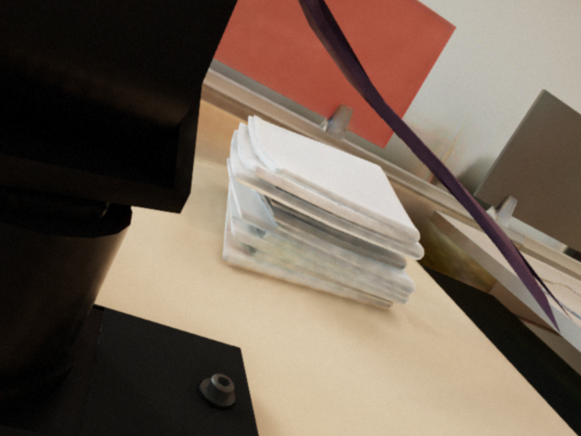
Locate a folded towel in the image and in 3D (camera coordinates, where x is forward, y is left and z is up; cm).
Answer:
(390, 294), at (42.3, -8.5, -6.5)

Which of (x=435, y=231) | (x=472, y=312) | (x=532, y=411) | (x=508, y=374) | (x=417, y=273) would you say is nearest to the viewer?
(x=532, y=411)

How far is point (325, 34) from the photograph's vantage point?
0.184 meters

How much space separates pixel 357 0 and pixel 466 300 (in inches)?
27.72

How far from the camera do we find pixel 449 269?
1.317m

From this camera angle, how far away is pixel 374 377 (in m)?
0.313

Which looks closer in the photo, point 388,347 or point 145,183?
point 145,183

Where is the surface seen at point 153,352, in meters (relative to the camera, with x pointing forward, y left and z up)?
(0.202, 0.055, -0.054)

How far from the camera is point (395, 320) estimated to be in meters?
0.424

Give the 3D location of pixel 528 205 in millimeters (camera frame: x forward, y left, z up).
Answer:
(1340, -635, 34)

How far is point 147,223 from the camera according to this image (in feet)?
1.145

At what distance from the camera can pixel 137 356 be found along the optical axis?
0.639 feet

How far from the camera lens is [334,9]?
1035 mm

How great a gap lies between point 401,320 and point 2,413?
33.7 centimetres

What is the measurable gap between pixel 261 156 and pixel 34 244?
29.4 centimetres

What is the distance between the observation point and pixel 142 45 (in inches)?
5.47

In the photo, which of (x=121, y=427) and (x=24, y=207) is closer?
(x=24, y=207)

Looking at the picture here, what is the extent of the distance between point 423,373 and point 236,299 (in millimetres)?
147
